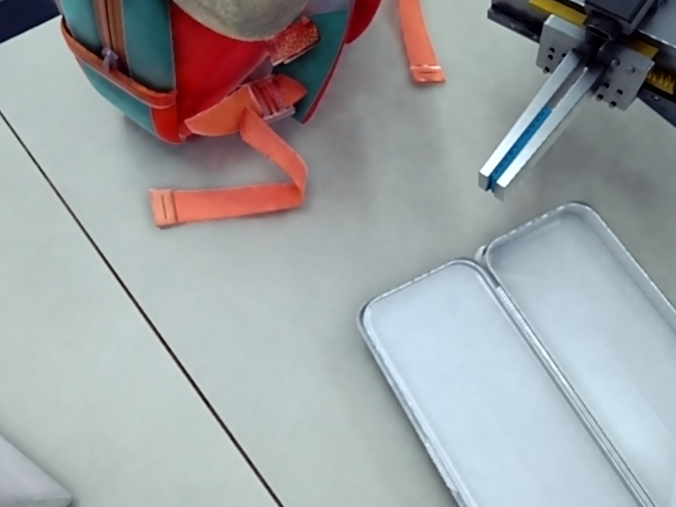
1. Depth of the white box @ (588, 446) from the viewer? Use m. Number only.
0.267
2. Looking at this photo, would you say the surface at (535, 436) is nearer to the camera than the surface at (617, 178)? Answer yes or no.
yes
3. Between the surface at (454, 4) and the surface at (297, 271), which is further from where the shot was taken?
surface at (454, 4)
